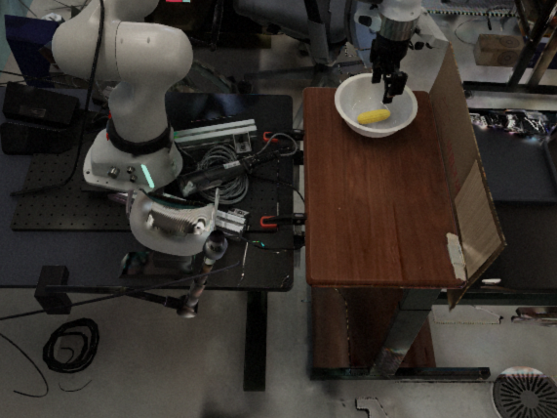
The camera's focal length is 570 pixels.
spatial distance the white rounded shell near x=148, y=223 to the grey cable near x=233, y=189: 0.9 ft
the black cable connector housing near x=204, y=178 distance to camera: 4.4 ft
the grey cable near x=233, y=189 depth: 4.5 ft
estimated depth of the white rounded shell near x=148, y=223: 3.8 ft
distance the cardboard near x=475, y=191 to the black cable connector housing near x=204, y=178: 2.0 ft
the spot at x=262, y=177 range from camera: 4.6 ft
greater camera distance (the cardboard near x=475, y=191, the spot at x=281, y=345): the spot at x=281, y=345
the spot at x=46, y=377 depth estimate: 6.1 ft
